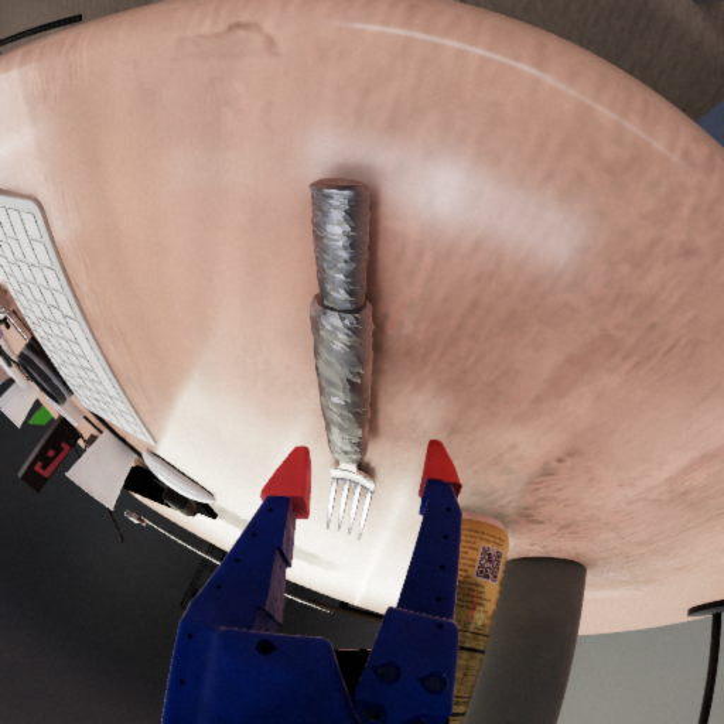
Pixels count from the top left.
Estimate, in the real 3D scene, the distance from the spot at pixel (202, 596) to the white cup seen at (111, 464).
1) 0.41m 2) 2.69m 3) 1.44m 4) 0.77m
1) 0.41m
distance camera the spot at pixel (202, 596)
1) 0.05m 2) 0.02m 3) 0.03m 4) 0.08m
4) 0.08m
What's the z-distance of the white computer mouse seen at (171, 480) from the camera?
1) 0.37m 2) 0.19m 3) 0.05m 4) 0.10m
1) 0.37m
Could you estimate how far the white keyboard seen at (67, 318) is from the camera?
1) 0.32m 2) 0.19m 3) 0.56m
2) 0.19m
